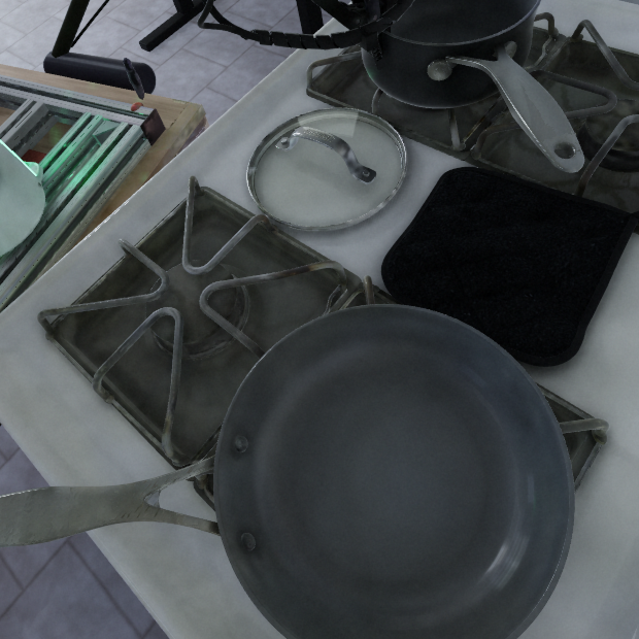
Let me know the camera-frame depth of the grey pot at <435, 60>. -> Approximately 0.433m.
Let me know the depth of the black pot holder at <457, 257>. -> Approximately 0.448m.
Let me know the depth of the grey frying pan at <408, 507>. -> Approximately 0.343m.
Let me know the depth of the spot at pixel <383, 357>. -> Approximately 0.384m.
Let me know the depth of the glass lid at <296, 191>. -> Approximately 0.505m.
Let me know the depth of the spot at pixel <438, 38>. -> Approximately 0.538m.
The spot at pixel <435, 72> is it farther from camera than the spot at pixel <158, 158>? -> no
